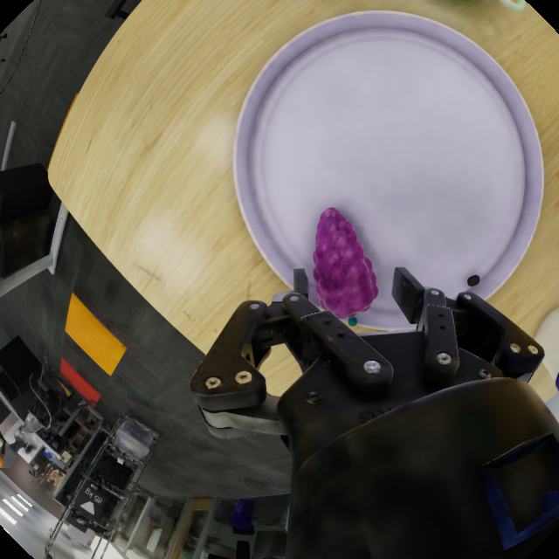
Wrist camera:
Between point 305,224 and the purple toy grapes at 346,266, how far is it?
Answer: about 51 mm
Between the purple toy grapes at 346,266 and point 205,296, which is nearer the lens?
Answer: the purple toy grapes at 346,266
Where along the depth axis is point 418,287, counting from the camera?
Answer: about 127 mm
